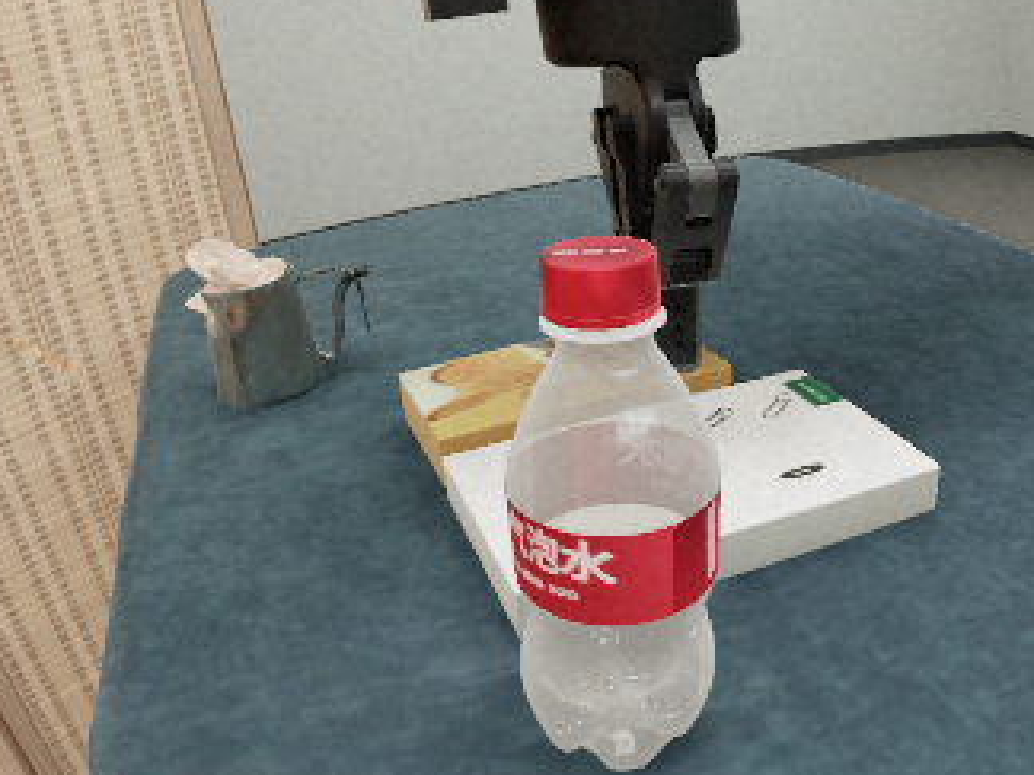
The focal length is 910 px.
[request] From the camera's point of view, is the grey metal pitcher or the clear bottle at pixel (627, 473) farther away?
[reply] the grey metal pitcher
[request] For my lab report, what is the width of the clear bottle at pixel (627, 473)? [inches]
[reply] about 2.2 inches
